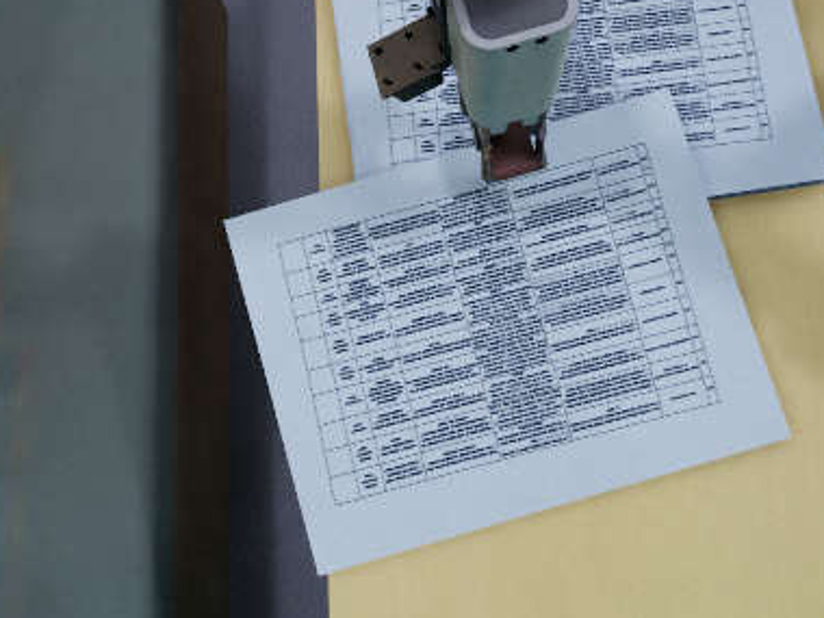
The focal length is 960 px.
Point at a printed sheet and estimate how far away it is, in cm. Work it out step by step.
Position in the image: (632, 315)
Endpoints: (271, 397), (728, 263)
Apparent size = sqrt((728 - 271)^2 + (397 - 263)^2) = 476 px
Physical size: about 27.9 cm
Depth = focal length * physical size / apparent size = 960 * 27.9 / 476 = 56.3 cm
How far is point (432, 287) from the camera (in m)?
0.571
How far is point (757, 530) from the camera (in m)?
0.539
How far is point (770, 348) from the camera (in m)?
0.562
